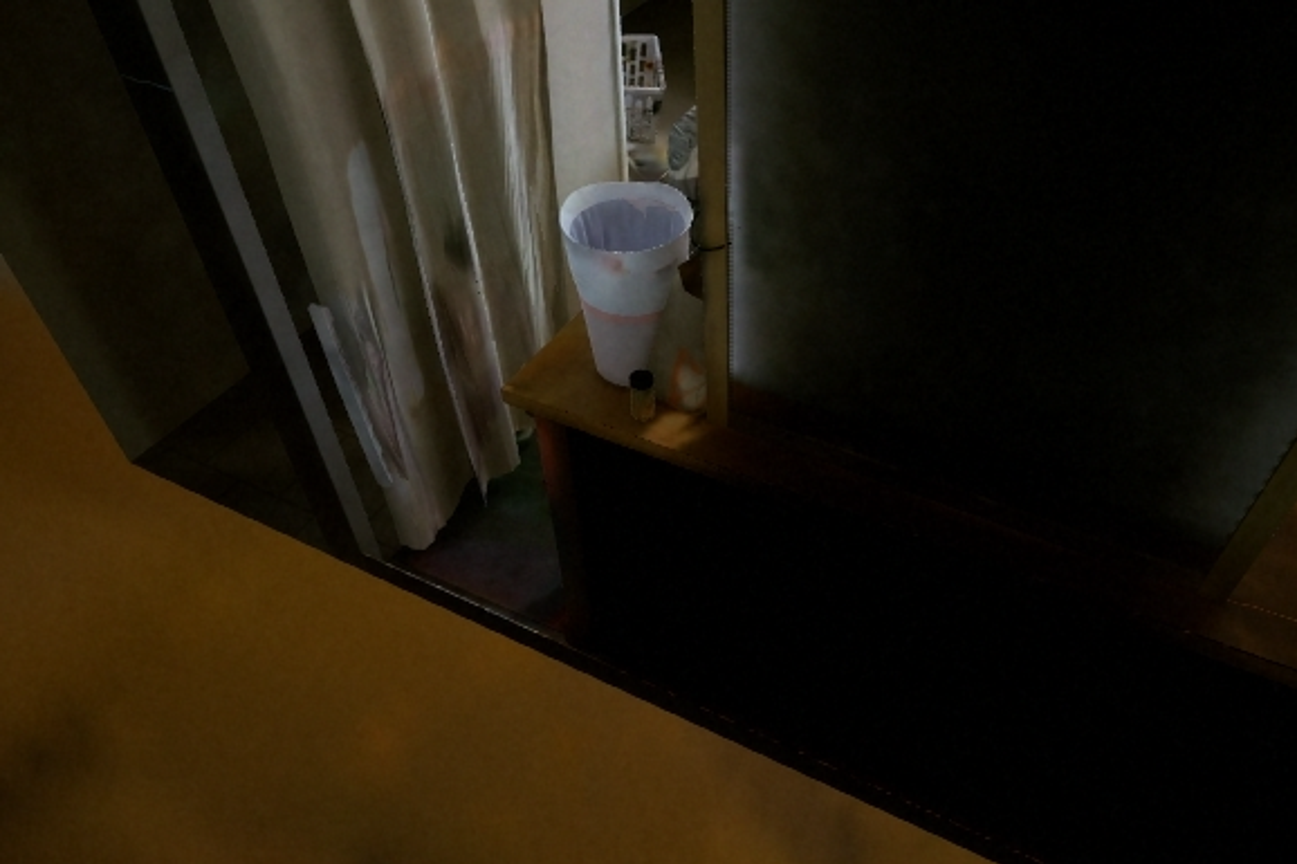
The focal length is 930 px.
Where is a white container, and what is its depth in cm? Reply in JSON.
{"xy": [629, 277], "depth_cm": 158.8}
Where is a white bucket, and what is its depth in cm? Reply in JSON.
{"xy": [618, 346], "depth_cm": 172.4}
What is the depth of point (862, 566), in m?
1.686
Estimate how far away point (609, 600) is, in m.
2.185
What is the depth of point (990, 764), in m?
1.903
